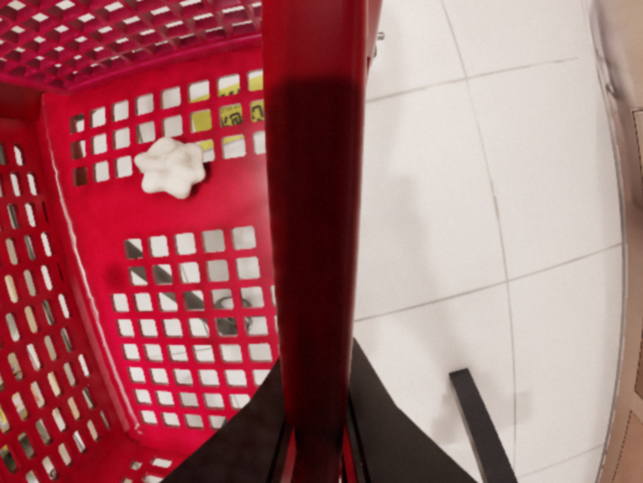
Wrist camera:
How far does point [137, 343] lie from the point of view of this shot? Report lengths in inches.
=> 13.2 in
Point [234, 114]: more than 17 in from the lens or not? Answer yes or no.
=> yes
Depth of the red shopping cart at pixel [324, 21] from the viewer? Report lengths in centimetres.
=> 2.6 cm
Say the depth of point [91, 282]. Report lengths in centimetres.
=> 33.1 cm
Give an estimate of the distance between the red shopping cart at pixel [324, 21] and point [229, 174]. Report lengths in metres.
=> 0.292 m
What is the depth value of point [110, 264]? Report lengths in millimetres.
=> 327 mm
